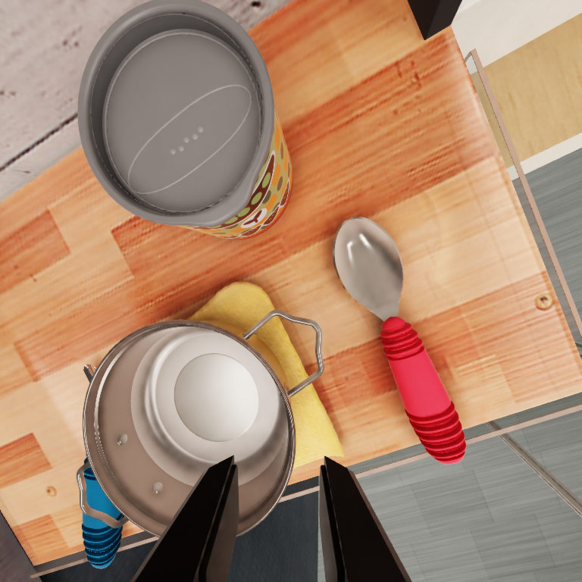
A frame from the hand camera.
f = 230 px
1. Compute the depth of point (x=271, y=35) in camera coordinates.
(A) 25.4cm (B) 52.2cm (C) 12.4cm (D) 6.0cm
(C)
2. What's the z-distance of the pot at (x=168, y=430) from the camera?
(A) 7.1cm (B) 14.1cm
(B)
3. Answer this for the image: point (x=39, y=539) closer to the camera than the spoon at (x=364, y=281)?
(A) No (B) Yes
(A)
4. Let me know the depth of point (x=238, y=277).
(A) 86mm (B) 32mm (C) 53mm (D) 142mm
(D)
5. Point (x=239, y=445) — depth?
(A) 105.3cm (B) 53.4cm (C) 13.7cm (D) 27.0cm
(C)
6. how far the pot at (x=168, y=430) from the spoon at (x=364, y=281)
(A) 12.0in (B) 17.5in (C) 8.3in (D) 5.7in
(D)
